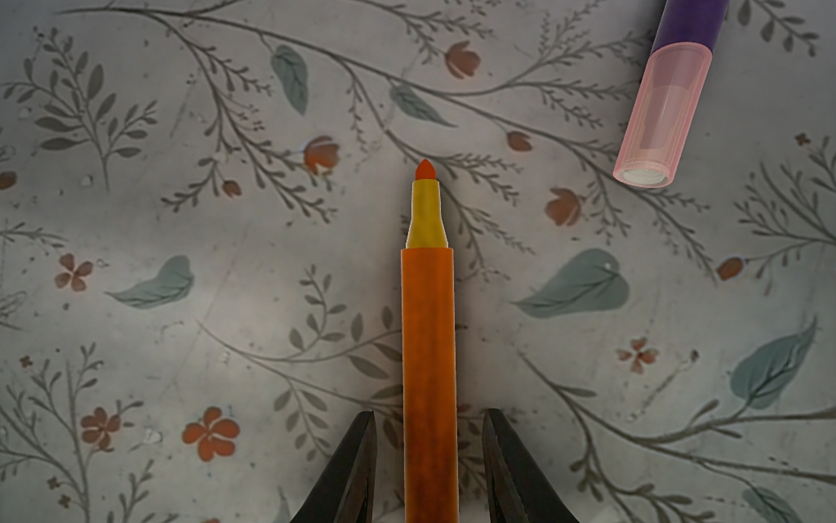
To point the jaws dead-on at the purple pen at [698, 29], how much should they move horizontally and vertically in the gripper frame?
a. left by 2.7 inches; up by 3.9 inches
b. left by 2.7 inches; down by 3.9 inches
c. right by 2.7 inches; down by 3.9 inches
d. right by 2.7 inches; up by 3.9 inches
d. right by 2.7 inches; up by 3.9 inches
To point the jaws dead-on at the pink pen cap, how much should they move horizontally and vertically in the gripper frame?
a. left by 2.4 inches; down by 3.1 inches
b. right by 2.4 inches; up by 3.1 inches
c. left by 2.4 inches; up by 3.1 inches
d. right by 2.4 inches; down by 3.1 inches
b. right by 2.4 inches; up by 3.1 inches
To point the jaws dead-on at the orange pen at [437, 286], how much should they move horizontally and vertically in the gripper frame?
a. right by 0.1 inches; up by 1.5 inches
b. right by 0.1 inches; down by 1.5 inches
a. right by 0.1 inches; up by 1.5 inches
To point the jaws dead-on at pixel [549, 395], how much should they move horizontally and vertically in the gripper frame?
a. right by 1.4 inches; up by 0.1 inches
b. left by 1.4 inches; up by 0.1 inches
a. right by 1.4 inches; up by 0.1 inches
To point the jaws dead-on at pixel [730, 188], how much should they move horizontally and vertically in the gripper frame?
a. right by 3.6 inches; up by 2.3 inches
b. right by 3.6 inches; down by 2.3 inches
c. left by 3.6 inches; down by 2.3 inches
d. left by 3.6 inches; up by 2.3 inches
a. right by 3.6 inches; up by 2.3 inches
